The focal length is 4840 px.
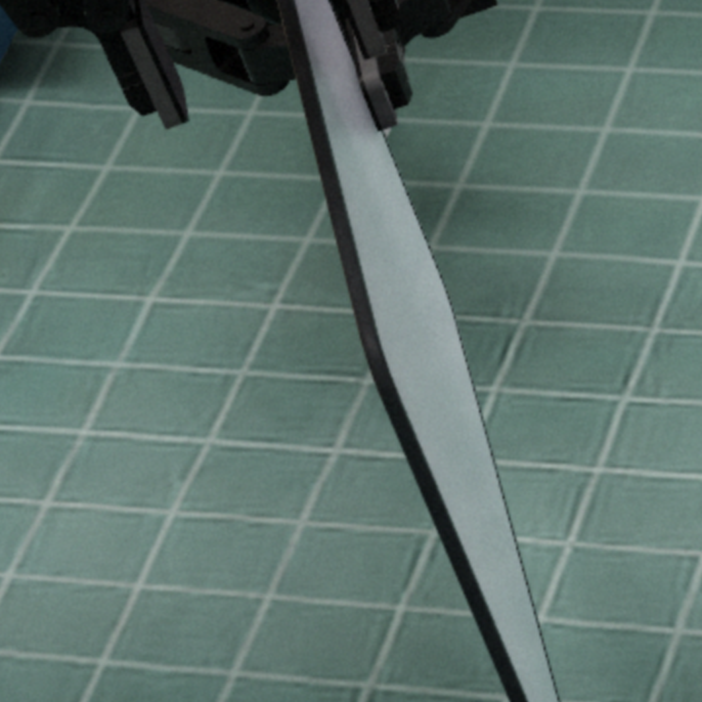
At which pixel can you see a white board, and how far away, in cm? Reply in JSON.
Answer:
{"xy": [425, 343], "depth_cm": 141.7}

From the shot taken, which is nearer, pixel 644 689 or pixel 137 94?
pixel 137 94

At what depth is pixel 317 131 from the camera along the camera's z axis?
1.312 m

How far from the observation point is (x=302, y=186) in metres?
1.800

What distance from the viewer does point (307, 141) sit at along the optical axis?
5.981ft

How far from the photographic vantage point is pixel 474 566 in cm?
130.3

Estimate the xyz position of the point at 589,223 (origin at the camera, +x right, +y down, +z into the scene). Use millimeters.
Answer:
(87, -46, 1754)

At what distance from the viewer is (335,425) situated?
1.684m

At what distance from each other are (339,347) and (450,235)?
2.82 inches

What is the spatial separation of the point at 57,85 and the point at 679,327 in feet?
1.009

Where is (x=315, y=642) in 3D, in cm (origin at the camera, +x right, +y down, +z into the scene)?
(-1.2, 9.6, 159.4)

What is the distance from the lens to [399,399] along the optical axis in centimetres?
124.3

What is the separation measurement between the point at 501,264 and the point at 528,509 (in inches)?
5.52

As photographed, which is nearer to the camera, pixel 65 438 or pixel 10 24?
pixel 65 438

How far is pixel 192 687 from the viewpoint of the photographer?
1.585m

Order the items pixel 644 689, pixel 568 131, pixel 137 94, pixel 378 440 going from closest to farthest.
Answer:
pixel 137 94 → pixel 644 689 → pixel 378 440 → pixel 568 131

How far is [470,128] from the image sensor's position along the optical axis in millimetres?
1814

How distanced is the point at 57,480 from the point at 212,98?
0.229 meters
